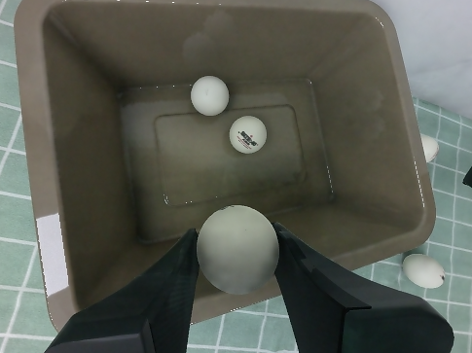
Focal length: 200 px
the white table tennis ball near (228, 263) physical width: 3.7 cm
camera-to-white table tennis ball near (228, 263) distance: 8.2 cm
